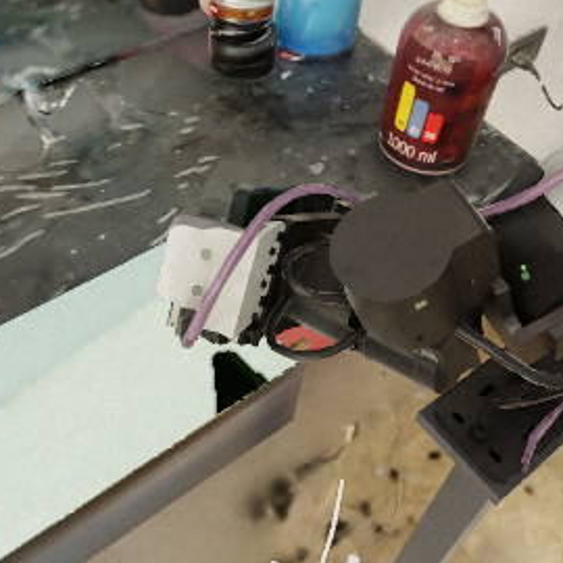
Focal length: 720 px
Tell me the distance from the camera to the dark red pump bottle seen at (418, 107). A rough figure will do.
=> 0.66 m
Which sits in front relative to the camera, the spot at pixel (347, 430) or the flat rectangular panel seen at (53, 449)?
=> The flat rectangular panel seen at (53, 449)
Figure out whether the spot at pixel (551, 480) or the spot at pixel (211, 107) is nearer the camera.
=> The spot at pixel (211, 107)
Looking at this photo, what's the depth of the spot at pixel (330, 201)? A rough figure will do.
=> 0.47 m
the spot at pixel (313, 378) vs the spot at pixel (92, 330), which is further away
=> The spot at pixel (313, 378)
